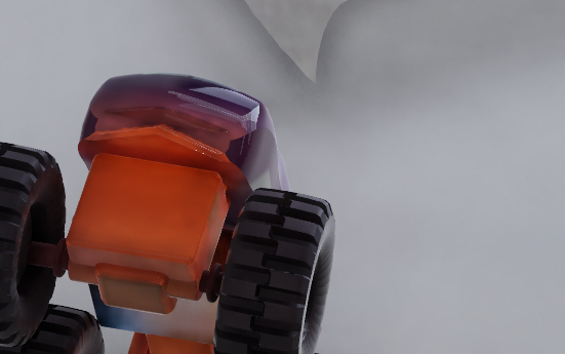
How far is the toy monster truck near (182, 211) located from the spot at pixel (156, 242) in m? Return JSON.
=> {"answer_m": 0.006}
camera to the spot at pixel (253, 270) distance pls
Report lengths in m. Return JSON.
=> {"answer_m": 0.632}
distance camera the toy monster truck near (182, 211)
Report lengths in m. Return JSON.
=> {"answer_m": 0.645}
